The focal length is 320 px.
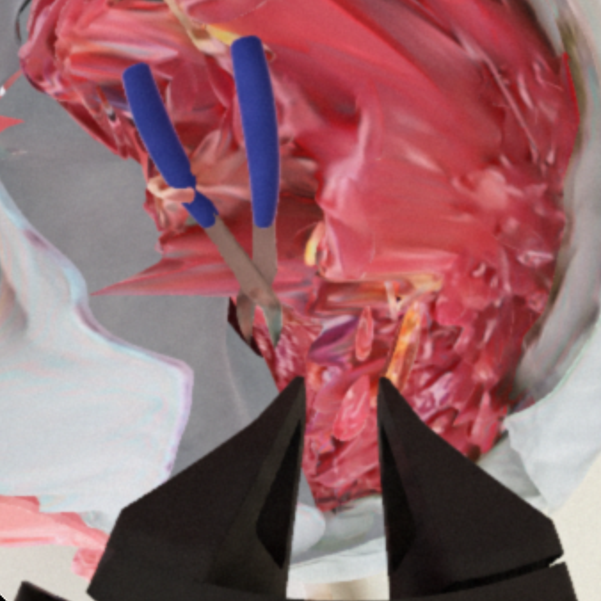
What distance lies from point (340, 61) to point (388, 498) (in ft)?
0.453

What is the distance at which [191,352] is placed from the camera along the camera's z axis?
0.245 meters

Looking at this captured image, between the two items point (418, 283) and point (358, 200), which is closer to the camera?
point (358, 200)

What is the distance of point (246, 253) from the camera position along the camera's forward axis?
138 mm

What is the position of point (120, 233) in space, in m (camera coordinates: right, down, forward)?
(-0.104, -0.036, 0.162)

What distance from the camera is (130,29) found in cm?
7.2

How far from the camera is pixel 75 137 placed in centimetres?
14.4

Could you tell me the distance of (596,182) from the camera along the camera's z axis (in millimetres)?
97

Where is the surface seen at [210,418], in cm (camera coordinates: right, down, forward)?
(-9.1, 11.7, 29.8)

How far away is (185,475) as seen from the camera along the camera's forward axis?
0.171ft

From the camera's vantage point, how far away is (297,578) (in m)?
0.251

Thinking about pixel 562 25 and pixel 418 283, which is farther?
pixel 418 283

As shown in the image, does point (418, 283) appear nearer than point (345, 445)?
Yes

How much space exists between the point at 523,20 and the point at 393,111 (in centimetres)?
13.3

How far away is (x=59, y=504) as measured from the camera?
0.110 m

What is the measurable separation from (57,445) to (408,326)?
0.742 feet

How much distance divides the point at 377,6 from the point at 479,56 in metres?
0.103

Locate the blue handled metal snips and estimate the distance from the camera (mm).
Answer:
[264,125], 90 mm

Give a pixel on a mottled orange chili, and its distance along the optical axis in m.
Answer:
(393, 368), 0.239 m
